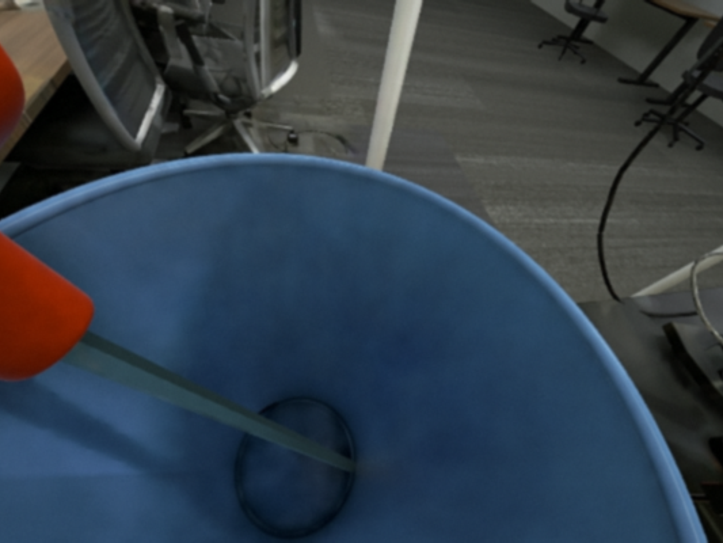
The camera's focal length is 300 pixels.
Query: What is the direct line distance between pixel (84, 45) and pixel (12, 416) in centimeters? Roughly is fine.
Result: 104 cm
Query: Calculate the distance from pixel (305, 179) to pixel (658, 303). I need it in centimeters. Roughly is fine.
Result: 50 cm
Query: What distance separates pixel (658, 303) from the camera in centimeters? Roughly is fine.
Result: 38 cm
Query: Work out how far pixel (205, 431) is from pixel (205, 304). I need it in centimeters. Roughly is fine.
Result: 6 cm
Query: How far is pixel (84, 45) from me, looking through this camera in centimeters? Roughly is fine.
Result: 68 cm
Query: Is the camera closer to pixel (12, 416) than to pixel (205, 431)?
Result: Yes
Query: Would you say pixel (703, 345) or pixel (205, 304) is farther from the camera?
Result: Pixel (703, 345)
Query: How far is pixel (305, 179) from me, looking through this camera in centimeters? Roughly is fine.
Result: 6 cm
